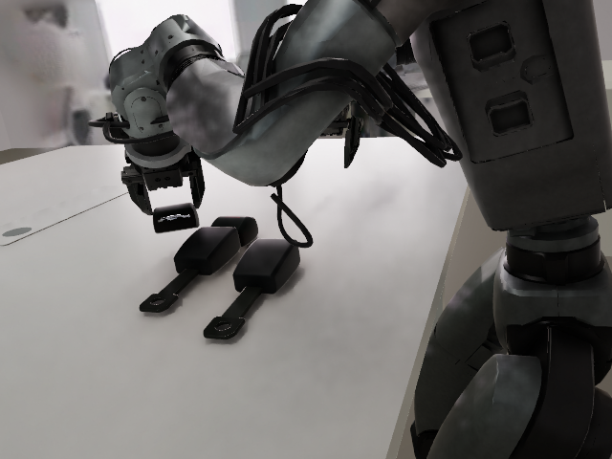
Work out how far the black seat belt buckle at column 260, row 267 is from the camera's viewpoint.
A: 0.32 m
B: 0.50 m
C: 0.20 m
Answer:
B
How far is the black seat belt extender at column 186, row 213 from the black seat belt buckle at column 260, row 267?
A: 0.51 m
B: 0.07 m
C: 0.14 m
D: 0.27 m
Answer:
C
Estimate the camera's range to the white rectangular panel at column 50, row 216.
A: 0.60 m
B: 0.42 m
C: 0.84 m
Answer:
C
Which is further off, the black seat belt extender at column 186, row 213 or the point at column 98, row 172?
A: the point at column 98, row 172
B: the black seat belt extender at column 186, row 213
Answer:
A
